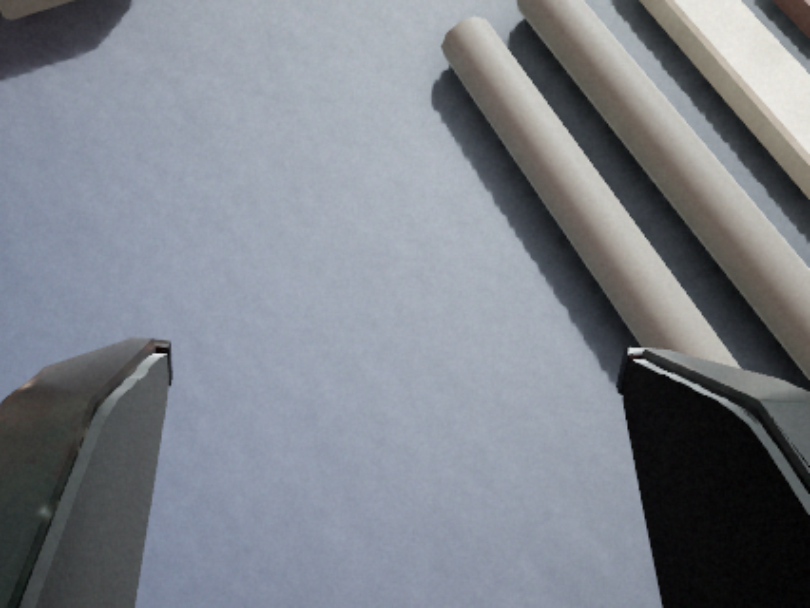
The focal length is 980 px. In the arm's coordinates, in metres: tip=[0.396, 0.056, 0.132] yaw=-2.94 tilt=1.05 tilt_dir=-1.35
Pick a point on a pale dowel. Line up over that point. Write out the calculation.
Pale dowel: pixel (774, 276)
Going straight down, the gripper lands: below the picture
Gap right in the picture ≈ 0.094 m
Gap up in the picture ≈ 0.079 m
Picture right, in the arm's axes = (cos(yaw), sin(yaw)) = (cos(-2.94), sin(-2.94)) = (-0.980, -0.200)
Picture up, in the arm's axes = (-sin(yaw), cos(yaw)) = (0.200, -0.980)
Move = gap right × picture right + gap up × picture up = 0.094 × (-0.980, -0.200) + 0.079 × (0.200, -0.980) = (-0.076, -0.096) m
Target = tip + move = (0.396, 0.056) + (-0.076, -0.096) = (0.320, -0.040) m
Length of the move = √((-0.076)² + (-0.096)²) = 0.122 m
Lined up to begin with (within 0.02 m)? 0.122 ≥ 0.02, so no
